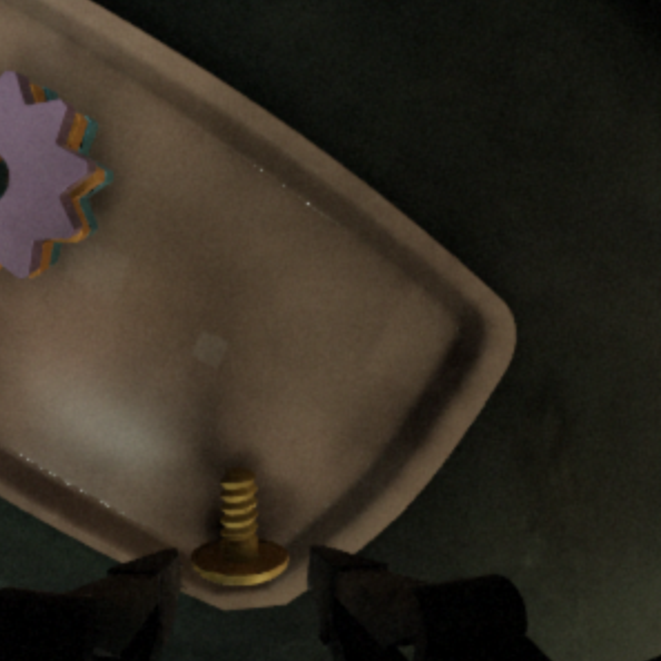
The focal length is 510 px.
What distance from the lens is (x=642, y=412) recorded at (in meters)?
0.203

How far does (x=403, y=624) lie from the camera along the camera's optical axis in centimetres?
8.0

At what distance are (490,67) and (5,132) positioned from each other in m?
0.142

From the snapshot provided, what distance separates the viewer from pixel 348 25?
0.438 ft

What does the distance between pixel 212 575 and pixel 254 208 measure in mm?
112

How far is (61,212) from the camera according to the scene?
0.344ft

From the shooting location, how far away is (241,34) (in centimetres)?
12.9

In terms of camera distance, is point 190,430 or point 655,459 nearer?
point 190,430

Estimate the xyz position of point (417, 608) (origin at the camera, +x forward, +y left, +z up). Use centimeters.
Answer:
(7.6, -1.6, -4.5)

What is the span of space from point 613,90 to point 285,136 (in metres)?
0.126

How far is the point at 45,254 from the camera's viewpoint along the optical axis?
118 mm

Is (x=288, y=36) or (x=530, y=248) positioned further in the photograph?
(x=530, y=248)

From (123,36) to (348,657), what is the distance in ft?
0.545

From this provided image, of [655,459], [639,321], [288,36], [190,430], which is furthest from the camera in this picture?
[655,459]

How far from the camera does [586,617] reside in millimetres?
249

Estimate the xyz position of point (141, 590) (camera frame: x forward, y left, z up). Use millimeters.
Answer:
(96, 39, -57)

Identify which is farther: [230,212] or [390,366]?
[390,366]

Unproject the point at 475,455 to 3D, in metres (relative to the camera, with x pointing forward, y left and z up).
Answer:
(0.188, -0.056, -0.047)

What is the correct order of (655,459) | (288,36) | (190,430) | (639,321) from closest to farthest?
(288,36) < (190,430) < (639,321) < (655,459)

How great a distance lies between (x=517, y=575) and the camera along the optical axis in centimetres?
21.9

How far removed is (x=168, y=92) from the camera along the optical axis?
0.402 ft

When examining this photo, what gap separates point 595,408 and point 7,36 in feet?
0.816

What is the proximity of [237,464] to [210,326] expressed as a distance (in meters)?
0.049
